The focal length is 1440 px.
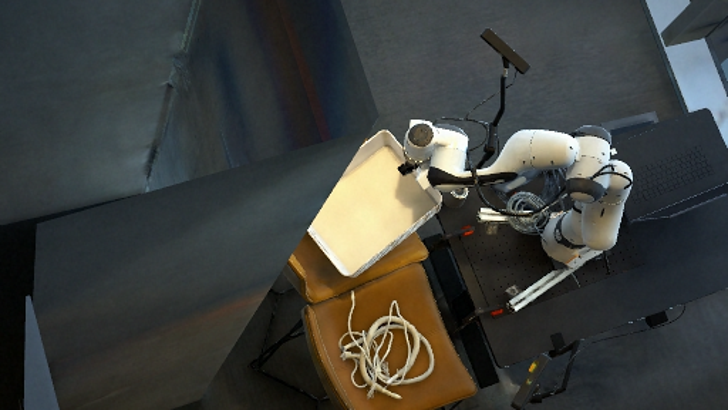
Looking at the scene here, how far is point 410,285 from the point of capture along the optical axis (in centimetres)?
449.4

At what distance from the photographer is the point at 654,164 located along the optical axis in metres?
4.677

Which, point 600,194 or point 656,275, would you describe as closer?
point 600,194

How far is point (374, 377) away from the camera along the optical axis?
437.4 cm

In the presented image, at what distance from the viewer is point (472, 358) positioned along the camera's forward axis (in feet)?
16.849

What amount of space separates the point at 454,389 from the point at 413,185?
0.640 meters

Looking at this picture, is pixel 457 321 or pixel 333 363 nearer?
pixel 333 363

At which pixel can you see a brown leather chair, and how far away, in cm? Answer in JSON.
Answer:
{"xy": [432, 389], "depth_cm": 440.9}

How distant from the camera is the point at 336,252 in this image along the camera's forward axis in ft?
14.637

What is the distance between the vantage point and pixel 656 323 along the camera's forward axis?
209.82 inches

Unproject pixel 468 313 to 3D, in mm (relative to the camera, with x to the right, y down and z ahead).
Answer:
(367, 382, 5057)

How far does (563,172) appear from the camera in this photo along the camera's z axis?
15.491 feet

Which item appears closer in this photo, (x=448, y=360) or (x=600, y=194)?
(x=600, y=194)

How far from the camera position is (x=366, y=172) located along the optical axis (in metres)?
4.496

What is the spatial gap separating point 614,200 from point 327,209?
932 millimetres

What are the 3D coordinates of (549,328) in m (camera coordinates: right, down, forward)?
(0.586, 0.388, 4.544)

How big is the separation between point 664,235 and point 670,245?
3.7 centimetres

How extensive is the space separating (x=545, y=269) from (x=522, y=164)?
737 millimetres
